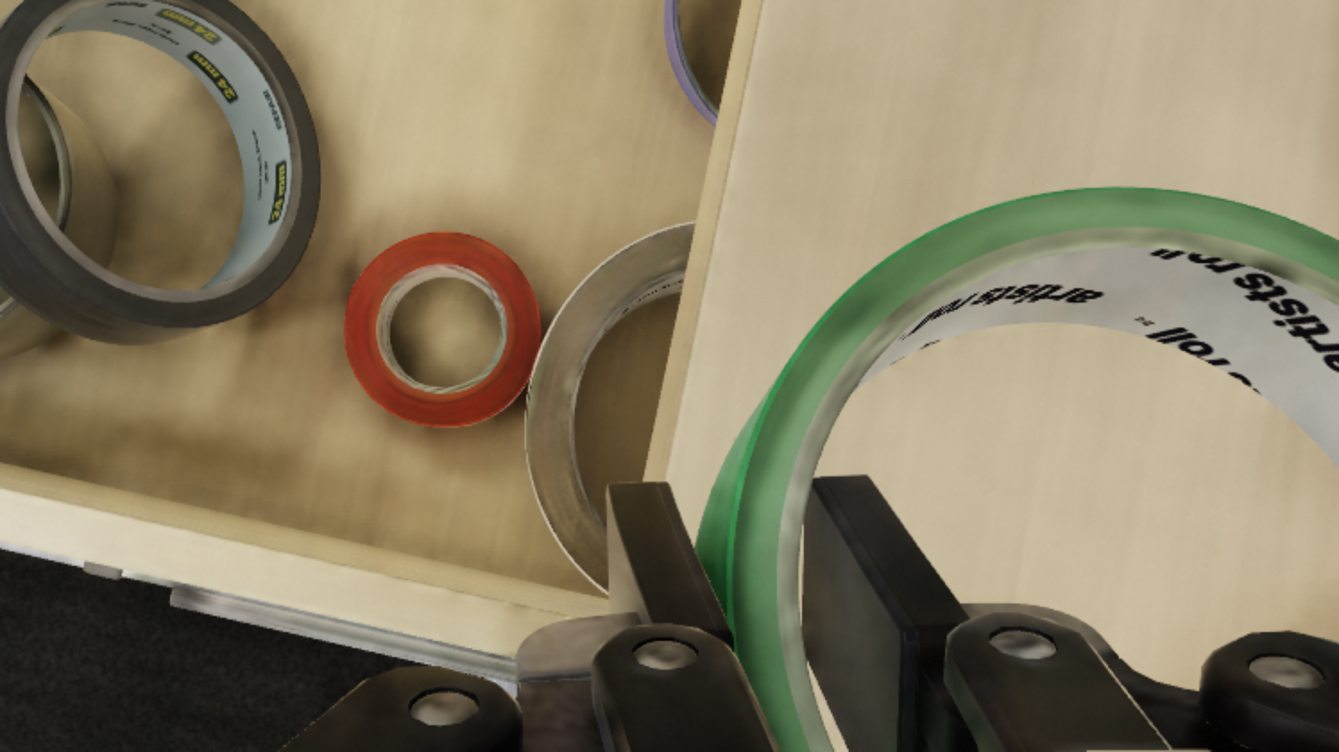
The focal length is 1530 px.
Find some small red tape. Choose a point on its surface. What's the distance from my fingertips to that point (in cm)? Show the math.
Where the fingertips would meet: at (745, 564), depth ~ 17.0 cm
Small red tape: at (376, 362), depth ~ 41.0 cm
Forward = object depth - fingertip depth = 41.0 - 17.0 = 24.0 cm
Right of the fingertips ~ -5.8 cm
Down from the fingertips ~ -1.2 cm
Straight-line distance = sqrt(forward**2 + right**2 + down**2) = sqrt(24.0**2 + (-5.8)**2 + (-1.2)**2) = 24.7 cm
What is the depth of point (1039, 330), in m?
0.275
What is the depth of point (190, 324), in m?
0.380
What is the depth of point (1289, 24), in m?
0.281
